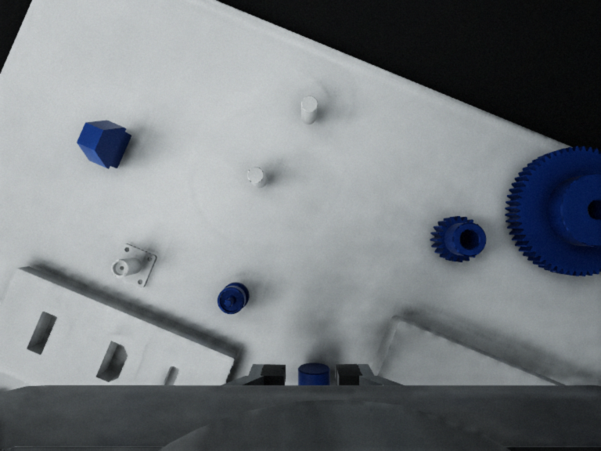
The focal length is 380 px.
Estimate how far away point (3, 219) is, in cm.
19.3
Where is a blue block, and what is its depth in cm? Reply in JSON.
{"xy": [106, 144], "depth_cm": 17.4}
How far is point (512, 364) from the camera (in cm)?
18.6
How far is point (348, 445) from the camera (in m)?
0.039
